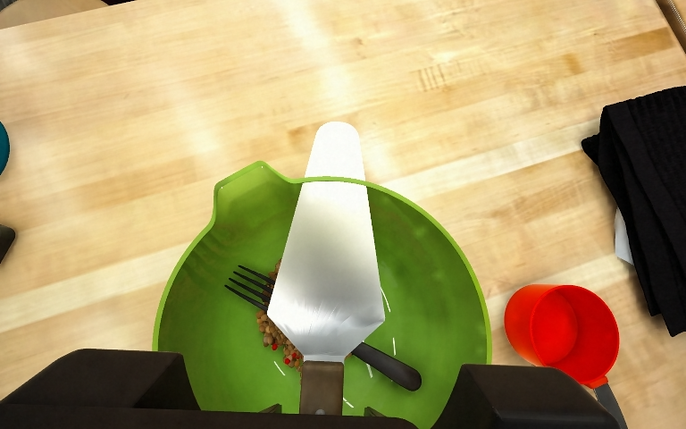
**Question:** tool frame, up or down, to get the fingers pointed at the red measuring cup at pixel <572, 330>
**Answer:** down

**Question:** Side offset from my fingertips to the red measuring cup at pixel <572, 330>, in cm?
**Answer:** right by 22 centimeters

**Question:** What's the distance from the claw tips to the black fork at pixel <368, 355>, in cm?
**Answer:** about 7 centimeters

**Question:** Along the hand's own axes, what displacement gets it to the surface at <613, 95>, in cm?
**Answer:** right by 31 centimeters, up by 19 centimeters, forward by 20 centimeters

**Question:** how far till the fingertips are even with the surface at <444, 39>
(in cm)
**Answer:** about 21 centimeters

